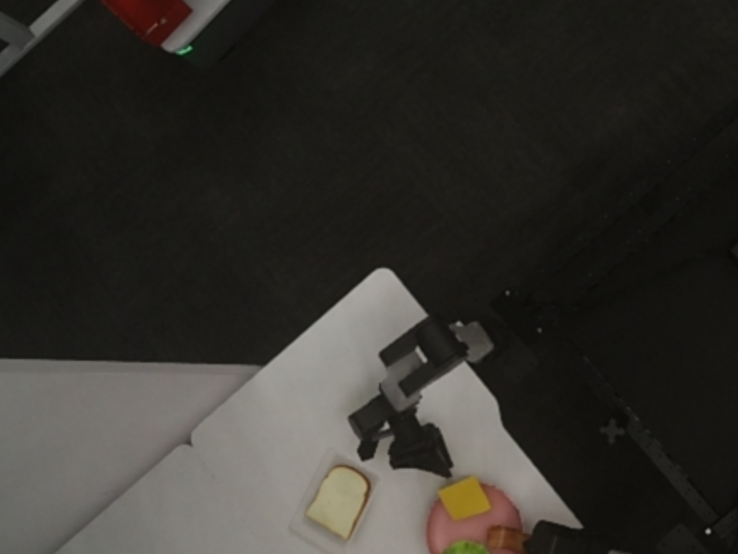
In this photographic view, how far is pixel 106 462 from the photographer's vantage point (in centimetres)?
184.0

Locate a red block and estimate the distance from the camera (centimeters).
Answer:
(152, 12), 276.7 centimeters

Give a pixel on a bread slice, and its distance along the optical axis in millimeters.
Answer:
(345, 484), 1891 millimeters

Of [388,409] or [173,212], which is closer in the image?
[388,409]

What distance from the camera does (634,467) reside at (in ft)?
7.97

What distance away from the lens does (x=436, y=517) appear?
1.84 m

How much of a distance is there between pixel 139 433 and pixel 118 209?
1.39m

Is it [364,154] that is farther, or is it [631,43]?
[364,154]

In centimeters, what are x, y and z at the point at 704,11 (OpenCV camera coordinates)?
(102.2, -81.1, 250.4)

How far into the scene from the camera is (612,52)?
101.52 inches

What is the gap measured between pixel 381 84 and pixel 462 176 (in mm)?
417

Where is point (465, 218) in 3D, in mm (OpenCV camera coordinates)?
(301, -183, 2665)

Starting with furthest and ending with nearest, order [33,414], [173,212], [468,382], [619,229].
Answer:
[173,212]
[619,229]
[468,382]
[33,414]

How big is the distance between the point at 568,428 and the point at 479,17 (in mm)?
1316

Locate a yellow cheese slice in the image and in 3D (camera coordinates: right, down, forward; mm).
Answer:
[456,496], at (184, 454, 1803)

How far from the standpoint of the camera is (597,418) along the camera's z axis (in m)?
2.48

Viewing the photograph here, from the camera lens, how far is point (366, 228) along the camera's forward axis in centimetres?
276.1

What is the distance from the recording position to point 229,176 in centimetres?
292.8

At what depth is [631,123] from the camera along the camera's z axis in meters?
2.54

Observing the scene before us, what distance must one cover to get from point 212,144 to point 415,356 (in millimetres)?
1693
